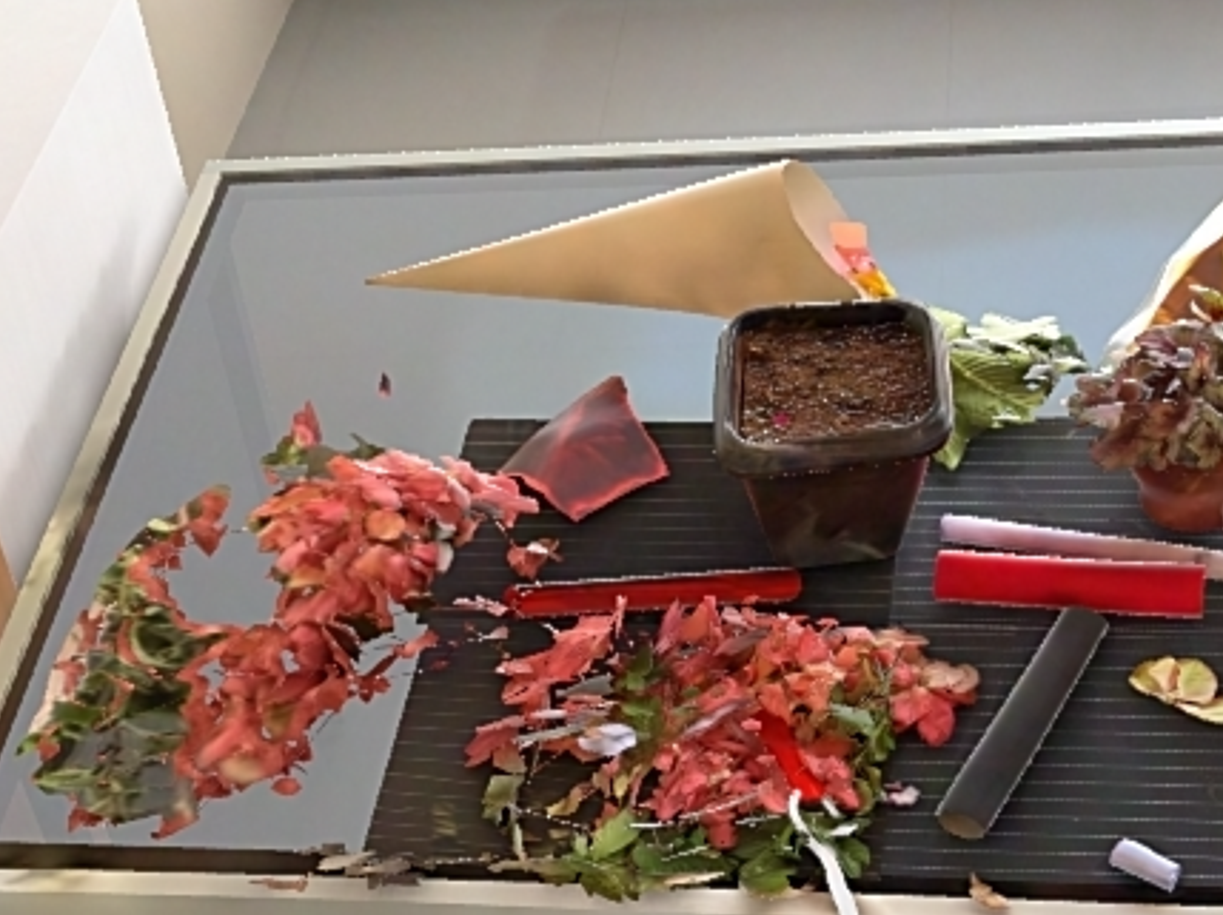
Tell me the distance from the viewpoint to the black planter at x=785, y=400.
2.33 metres.
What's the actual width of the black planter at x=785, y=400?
0.21 metres.
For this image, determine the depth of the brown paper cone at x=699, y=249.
2.61 metres.
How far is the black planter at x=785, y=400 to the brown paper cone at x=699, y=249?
0.33 metres.
